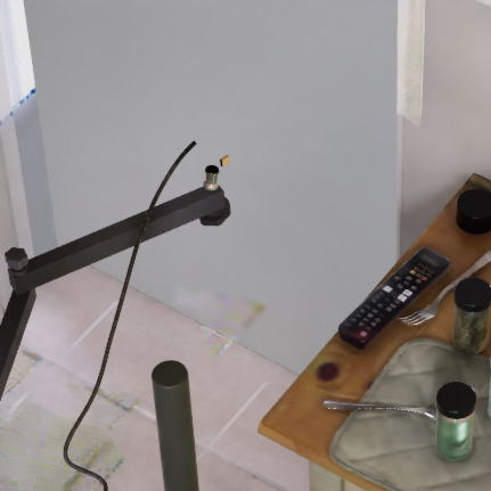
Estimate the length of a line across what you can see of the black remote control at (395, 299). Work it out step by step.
Physical size ≈ 4.3 cm
Edges: (381, 284), (405, 310)
Size in pixels = sqrt((405 - 381)^2 + (310 - 284)^2) = 35 px
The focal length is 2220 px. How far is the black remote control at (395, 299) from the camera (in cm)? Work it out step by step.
Distance = focal length * physical size / size in pixels = 2220 * 4.3 / 35 = 272.7 cm
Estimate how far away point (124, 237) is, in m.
2.312
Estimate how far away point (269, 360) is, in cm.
375.4
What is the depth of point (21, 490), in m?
3.572
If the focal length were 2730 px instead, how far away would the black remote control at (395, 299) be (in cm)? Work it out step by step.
Distance = focal length * physical size / size in pixels = 2730 * 4.3 / 35 = 335.4 cm
